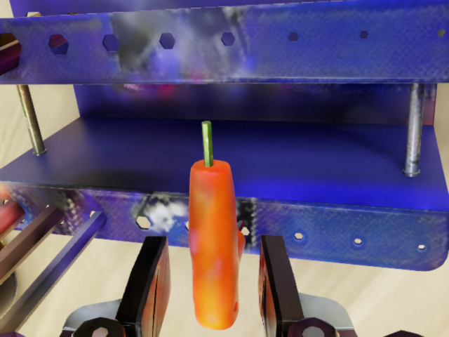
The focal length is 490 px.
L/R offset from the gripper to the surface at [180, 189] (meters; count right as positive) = -0.014
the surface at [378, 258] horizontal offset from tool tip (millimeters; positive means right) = 59
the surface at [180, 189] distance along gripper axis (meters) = 0.042
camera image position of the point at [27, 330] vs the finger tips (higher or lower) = lower
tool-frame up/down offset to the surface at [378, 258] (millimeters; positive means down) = 13
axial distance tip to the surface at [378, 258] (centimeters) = 1.8
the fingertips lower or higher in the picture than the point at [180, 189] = lower
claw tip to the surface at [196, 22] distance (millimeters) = 76
